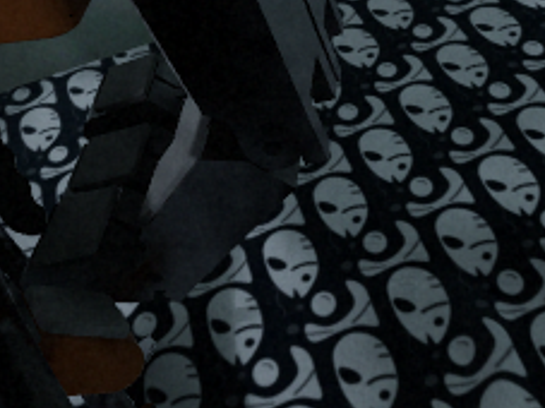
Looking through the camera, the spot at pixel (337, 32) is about 9 inches away.
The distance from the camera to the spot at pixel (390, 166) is 17 inches.
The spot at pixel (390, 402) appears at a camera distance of 13 inches.
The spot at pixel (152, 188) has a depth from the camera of 9 inches.
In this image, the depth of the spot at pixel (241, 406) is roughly 14 inches.
